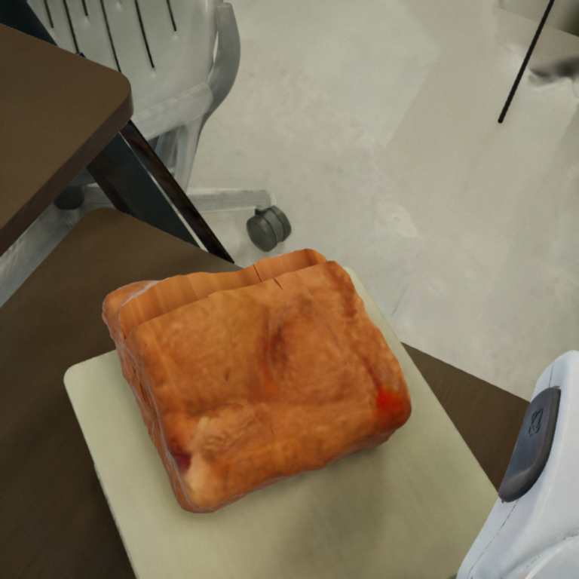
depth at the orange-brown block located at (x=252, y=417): 30.0 cm
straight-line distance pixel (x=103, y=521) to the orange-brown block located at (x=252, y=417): 17.8 cm
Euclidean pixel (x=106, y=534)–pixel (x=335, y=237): 106.7 cm
